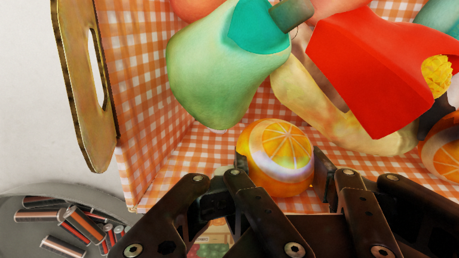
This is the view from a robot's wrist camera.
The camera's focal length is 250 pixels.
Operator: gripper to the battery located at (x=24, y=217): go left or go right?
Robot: left
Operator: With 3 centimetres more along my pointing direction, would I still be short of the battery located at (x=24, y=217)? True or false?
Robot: true
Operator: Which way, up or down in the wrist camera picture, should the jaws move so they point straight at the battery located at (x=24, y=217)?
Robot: down
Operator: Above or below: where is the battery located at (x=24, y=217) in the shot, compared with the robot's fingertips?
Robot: below
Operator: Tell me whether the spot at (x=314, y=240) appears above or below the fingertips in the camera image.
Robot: below
